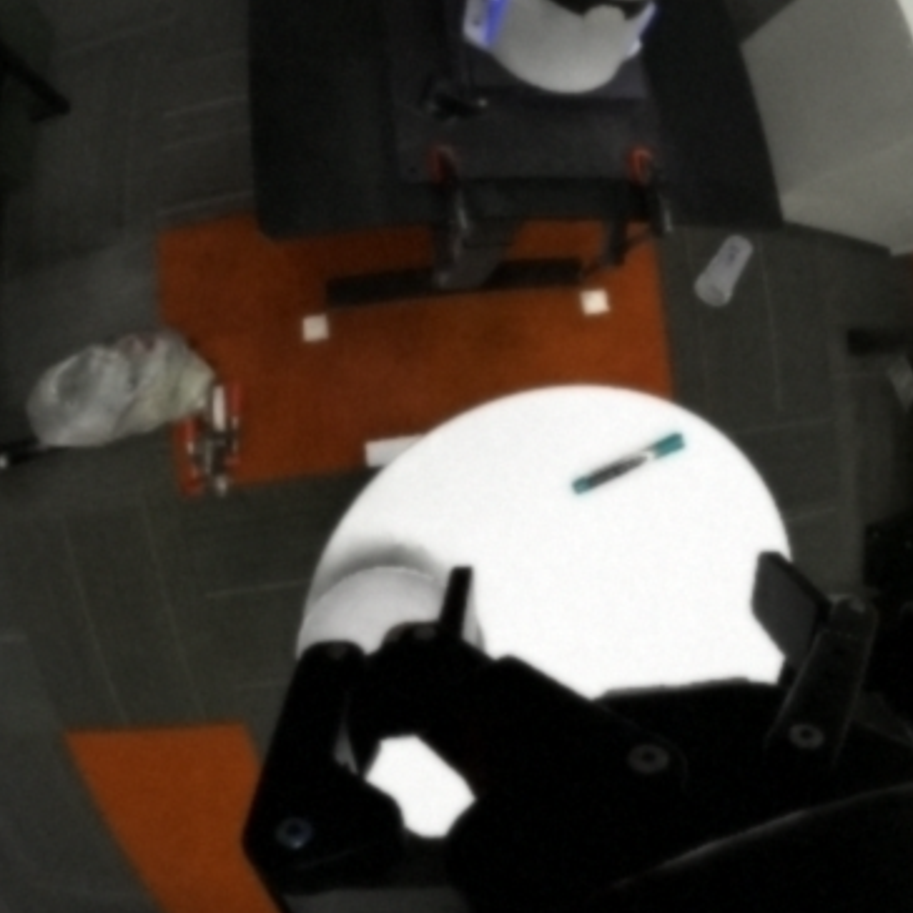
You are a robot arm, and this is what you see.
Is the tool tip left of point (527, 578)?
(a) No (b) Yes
a
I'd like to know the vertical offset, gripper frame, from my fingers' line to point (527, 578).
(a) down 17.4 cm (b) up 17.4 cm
a
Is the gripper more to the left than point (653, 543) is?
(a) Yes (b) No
a
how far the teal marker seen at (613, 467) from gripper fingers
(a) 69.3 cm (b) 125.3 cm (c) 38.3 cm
c
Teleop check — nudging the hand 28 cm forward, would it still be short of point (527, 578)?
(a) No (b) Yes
b
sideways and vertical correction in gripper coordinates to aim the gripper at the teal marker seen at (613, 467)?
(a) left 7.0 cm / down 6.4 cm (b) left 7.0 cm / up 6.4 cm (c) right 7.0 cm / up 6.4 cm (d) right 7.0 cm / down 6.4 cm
d
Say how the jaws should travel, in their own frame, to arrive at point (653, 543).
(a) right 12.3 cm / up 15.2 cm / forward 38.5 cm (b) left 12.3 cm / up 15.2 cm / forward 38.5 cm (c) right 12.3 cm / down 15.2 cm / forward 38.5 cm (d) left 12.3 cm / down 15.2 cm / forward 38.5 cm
c
